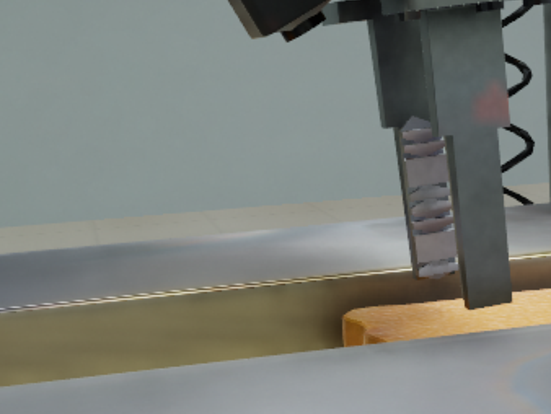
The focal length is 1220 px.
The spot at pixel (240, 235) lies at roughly 47.6 centimeters from the camera.
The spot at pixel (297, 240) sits 45.2 centimeters from the camera.
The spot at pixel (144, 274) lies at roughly 40.2 centimeters from the camera.
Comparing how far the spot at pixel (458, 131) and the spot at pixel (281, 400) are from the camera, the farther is the spot at pixel (458, 131).
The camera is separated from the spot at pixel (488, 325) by 33.4 centimeters.
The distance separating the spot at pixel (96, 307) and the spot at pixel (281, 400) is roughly 13.4 centimeters.
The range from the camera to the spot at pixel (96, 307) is 36.5 centimeters.
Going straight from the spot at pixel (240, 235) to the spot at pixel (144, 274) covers 8.0 centimeters.
